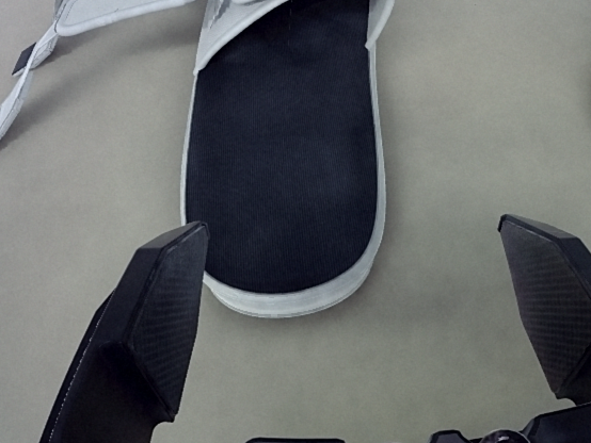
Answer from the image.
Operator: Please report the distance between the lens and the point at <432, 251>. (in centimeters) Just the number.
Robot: 15.9
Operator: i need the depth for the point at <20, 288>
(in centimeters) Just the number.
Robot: 16.3
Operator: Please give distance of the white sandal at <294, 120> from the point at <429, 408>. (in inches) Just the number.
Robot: 5.1
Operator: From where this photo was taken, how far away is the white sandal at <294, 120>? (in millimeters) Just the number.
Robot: 157
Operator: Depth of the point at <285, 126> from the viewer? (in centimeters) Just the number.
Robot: 15.6
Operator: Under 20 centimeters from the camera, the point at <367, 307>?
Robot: yes
